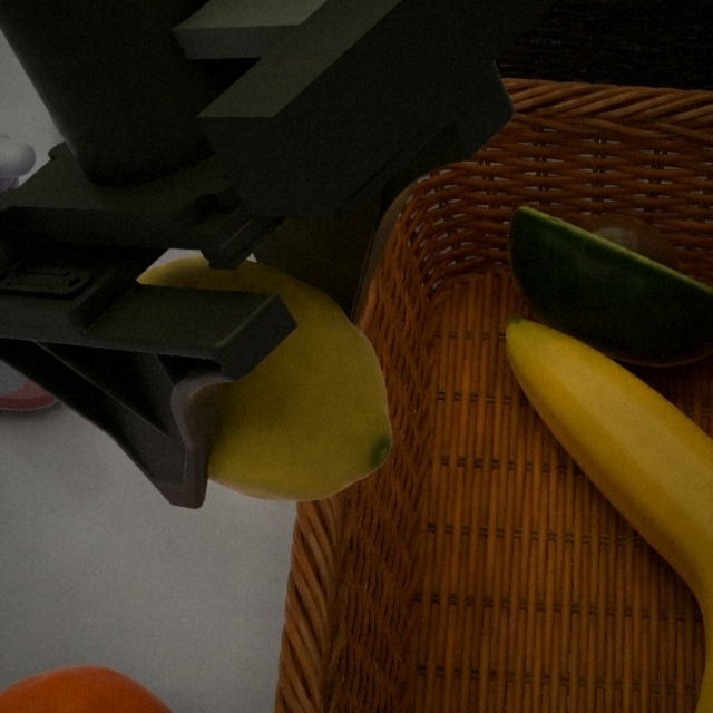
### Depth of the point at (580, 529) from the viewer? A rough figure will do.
93 cm

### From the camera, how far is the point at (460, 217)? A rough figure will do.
99 cm

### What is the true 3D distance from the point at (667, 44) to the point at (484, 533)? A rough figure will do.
21 cm

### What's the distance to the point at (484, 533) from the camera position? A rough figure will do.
93 cm

